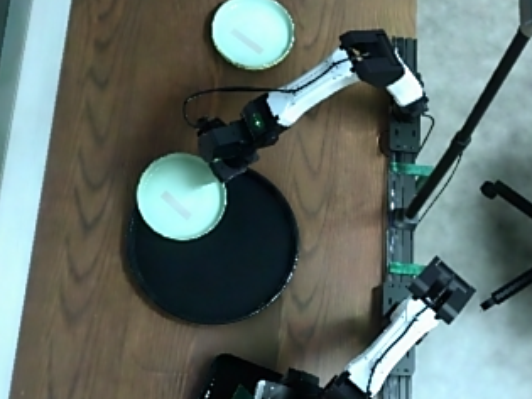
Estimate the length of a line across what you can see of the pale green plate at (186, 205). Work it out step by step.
Real span ≈ 18.6 cm
Edges: (150, 164), (212, 227)
Apparent span = √((212 - 150)² + (227 - 164)²) = 88 px
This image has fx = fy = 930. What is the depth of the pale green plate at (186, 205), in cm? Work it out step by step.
Distance from the camera = focal length · real span / apparent span = 930 · 18.6 / 88 = 196.6 cm
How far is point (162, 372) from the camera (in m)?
1.886
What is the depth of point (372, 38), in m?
1.702
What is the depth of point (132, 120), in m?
2.047
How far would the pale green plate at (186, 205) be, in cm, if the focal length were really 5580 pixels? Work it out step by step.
Distance from the camera = focal length · real span / apparent span = 5580 · 18.6 / 88 = 1179.4 cm
